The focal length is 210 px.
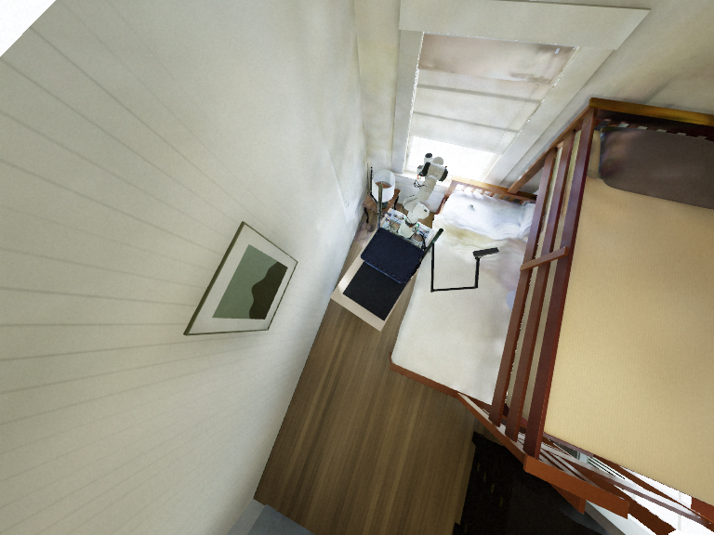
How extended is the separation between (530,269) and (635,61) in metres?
1.243

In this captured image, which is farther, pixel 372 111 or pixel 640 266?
pixel 372 111

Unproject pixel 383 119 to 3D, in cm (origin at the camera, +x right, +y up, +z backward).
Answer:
(25.6, 143.1, -200.7)

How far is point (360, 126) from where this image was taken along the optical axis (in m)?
2.054

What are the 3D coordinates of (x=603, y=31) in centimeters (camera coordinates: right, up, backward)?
(129.0, 123.6, -108.7)

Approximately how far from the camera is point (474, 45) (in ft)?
4.290

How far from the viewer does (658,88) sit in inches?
47.91

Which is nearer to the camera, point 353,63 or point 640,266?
point 640,266

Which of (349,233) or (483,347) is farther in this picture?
(349,233)

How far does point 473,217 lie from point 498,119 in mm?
882

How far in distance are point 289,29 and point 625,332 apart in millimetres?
2089

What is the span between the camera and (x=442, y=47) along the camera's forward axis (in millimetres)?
1364

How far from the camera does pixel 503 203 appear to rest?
225.5cm

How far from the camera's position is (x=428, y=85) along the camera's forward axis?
161.1cm

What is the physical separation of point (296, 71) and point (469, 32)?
1.102 metres

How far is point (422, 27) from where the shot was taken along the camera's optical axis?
1.307 metres

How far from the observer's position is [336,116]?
1.550 m
